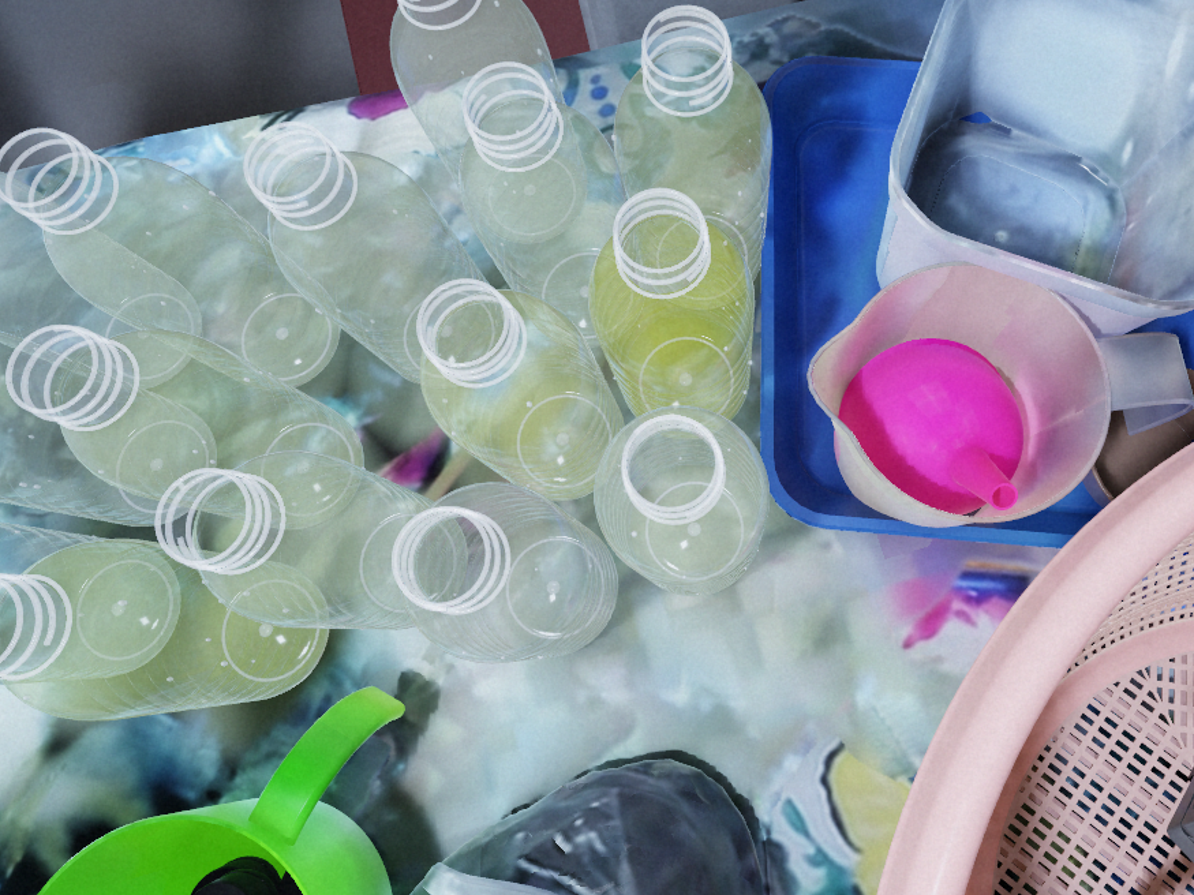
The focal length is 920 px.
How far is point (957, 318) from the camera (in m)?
0.401
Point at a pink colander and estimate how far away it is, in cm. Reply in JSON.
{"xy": [966, 752], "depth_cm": 21.4}
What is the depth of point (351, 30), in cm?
88.6
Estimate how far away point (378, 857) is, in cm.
40.6
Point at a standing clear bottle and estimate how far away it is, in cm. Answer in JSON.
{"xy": [689, 500], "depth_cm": 44.4}
